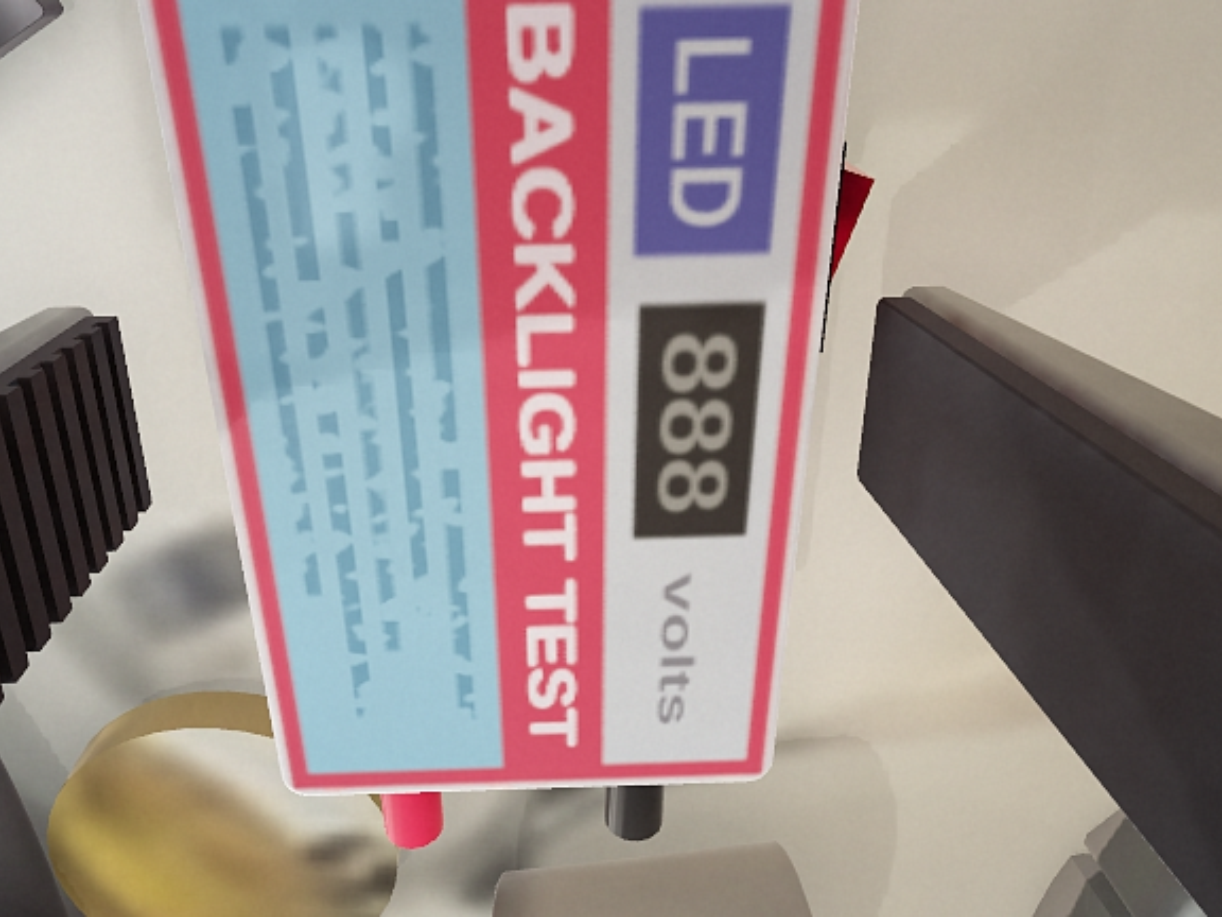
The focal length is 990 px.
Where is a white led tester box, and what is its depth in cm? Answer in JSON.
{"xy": [493, 310], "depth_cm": 8.8}
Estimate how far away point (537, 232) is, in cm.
8.5
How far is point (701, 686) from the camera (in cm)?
10.8
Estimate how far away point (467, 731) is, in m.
0.110
